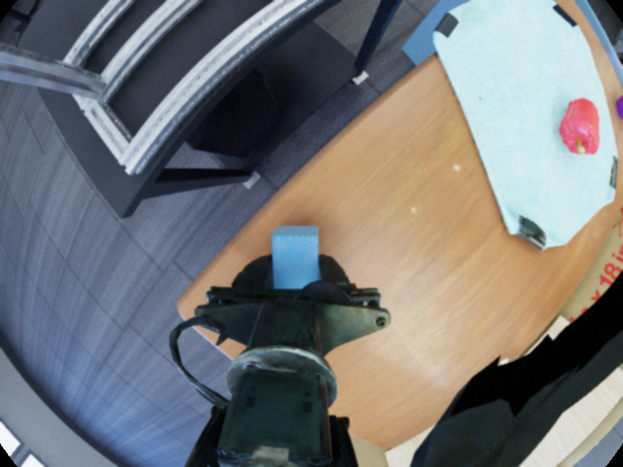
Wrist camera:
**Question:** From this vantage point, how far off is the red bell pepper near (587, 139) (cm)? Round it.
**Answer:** 13

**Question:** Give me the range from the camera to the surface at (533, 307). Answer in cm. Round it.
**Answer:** 22

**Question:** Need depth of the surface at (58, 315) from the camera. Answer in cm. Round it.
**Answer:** 103

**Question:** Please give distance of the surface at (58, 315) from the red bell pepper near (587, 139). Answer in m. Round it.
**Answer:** 2.17

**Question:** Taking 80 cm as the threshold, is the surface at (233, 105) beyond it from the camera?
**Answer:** nope

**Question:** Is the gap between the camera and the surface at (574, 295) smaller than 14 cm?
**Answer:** nope

